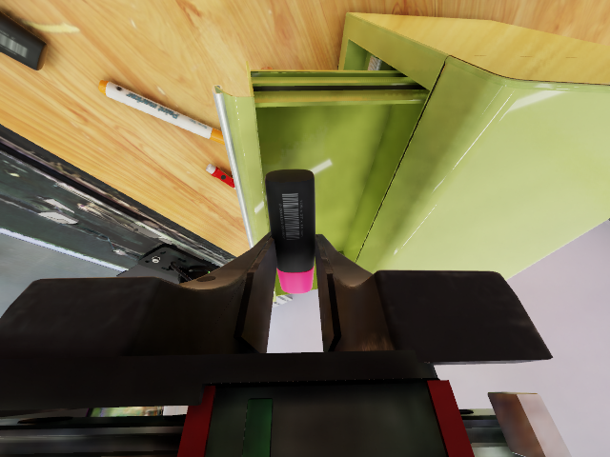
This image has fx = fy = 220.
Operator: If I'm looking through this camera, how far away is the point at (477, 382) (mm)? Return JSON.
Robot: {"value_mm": 408}
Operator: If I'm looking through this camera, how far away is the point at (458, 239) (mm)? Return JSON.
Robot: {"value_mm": 153}
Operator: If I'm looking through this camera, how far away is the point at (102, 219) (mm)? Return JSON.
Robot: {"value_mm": 299}
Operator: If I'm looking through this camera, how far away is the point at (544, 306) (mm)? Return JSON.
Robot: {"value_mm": 419}
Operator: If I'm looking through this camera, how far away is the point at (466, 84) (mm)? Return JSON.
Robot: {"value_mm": 92}
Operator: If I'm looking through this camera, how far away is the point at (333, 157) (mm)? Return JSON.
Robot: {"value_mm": 201}
